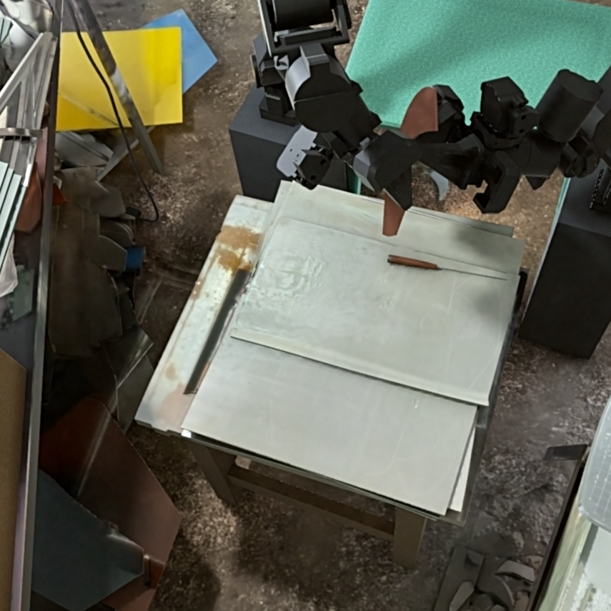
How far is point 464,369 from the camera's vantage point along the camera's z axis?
3.507 feet

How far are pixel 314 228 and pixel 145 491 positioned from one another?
48.9 centimetres

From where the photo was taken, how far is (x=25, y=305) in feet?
3.46

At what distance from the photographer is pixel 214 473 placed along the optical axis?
1.34 meters

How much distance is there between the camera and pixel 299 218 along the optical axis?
1.21 meters

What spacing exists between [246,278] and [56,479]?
0.45 metres

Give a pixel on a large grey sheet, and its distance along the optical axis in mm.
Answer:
(379, 448), 1031 mm

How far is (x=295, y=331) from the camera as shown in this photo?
1112 mm

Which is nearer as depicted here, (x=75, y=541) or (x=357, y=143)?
(x=357, y=143)

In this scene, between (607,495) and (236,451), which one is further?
(236,451)

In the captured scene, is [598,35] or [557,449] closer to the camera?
[557,449]

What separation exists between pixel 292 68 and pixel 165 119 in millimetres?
1013

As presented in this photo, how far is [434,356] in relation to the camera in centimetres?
108.0

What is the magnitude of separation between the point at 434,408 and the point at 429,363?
61 millimetres

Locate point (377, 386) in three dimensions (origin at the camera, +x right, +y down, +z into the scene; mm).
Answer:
(94, 105, 1072)

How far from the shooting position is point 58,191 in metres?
1.39

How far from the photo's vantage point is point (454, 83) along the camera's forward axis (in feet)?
4.83

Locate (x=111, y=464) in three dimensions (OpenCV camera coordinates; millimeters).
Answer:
(-306, 251, 1321)
